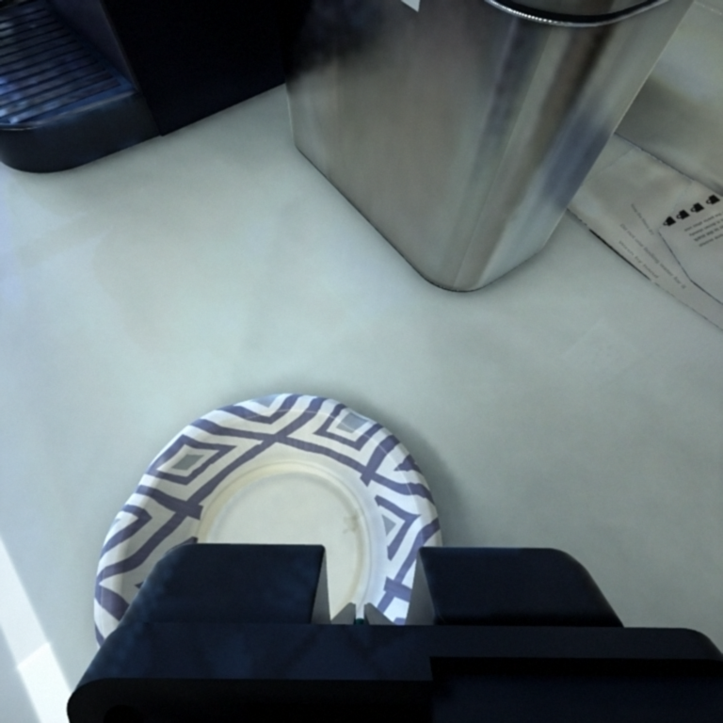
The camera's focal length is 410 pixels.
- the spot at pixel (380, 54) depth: 8.5 inches.
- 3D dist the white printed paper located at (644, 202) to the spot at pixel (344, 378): 11.8 inches.
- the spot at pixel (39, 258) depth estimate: 11.6 inches.
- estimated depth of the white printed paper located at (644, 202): 13.5 inches.
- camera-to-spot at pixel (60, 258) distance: 11.6 inches.
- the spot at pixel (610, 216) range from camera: 13.1 inches.
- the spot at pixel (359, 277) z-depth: 11.7 inches.
